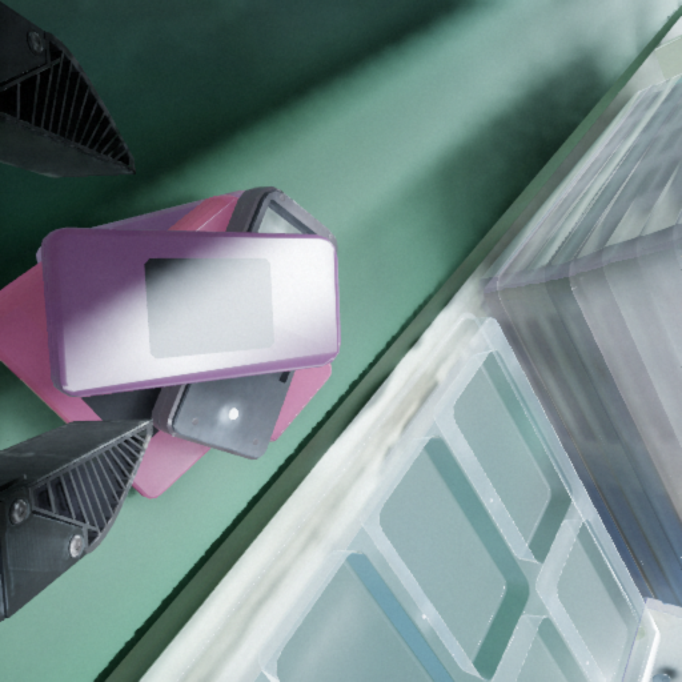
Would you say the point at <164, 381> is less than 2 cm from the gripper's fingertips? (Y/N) N
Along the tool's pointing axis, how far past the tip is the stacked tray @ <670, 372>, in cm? 20.1 cm
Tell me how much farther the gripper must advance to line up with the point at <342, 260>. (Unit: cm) 19.5 cm
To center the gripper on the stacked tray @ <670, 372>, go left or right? right
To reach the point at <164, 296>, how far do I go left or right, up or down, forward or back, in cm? right: 0.8 cm / up: 0.1 cm / forward: 1.3 cm
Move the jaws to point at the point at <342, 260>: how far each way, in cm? right: 4.8 cm / up: 1.9 cm
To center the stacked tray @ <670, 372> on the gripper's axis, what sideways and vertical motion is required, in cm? right: 24.8 cm / down: 4.9 cm
